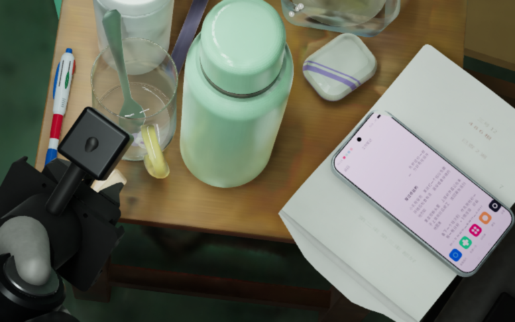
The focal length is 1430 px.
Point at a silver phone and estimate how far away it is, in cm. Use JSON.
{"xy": [458, 221], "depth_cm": 124.0}
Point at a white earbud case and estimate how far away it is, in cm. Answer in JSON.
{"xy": [340, 71], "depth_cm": 126.6}
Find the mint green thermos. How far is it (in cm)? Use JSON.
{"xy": [247, 129], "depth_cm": 109.7}
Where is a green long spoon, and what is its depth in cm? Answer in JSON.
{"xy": [114, 33], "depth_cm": 113.8}
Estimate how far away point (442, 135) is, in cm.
126.8
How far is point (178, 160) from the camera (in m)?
1.254
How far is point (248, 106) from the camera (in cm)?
106.3
